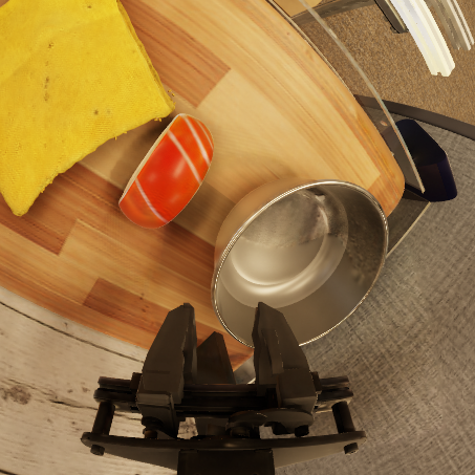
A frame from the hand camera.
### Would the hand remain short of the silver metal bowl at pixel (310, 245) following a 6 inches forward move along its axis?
no

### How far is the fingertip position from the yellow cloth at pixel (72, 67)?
approximately 5.6 inches

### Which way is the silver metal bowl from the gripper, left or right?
right

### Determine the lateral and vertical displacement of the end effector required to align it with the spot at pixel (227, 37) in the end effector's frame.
right by 0.1 inches; up by 5.2 inches

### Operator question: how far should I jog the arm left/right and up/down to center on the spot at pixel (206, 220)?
left by 0.4 inches; up by 1.0 inches

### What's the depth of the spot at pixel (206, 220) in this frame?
approximately 6.6 inches

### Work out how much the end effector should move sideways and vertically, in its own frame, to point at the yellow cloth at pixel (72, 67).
left by 2.8 inches; up by 4.7 inches

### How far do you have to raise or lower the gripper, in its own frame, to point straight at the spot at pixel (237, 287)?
down by 1.1 inches

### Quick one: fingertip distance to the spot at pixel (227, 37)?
approximately 5.8 inches

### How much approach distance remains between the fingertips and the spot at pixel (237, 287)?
approximately 2.5 inches

